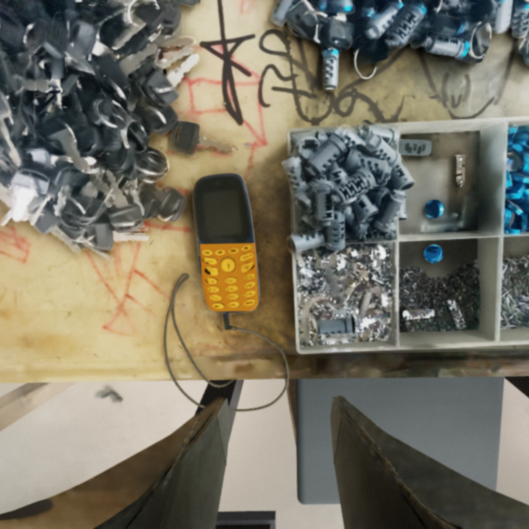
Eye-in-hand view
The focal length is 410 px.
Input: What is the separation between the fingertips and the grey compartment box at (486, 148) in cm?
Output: around 30.7cm
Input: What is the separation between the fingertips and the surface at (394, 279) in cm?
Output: around 23.3cm
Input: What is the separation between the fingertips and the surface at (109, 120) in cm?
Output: around 27.4cm
